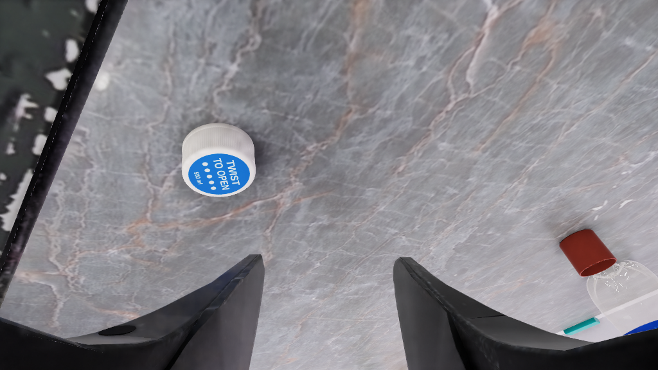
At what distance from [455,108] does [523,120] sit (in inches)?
1.76

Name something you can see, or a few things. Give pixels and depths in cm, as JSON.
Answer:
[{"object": "reddish-brown hollow cylinder", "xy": [586, 259], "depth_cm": 29.9}, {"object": "teal block", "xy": [581, 325], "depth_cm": 57.8}]

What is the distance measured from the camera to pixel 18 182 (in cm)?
15.4

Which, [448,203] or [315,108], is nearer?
[315,108]

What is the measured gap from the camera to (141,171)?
0.16 metres

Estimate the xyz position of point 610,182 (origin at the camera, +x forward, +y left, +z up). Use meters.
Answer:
(0.261, -0.200, 0.002)

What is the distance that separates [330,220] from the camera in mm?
224

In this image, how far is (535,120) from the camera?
19.5 centimetres

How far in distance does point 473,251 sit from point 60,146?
283 mm

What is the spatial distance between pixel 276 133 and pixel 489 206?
16.4cm

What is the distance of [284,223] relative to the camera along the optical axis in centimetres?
21.6

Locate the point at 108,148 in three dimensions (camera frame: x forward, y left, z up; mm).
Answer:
(151, 90, 15)

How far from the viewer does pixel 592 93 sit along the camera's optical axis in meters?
0.19

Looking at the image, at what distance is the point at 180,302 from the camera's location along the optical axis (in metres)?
0.09

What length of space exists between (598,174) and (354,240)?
6.78 inches

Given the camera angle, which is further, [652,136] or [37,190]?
[652,136]

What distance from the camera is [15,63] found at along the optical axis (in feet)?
0.39

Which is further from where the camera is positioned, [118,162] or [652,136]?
[652,136]
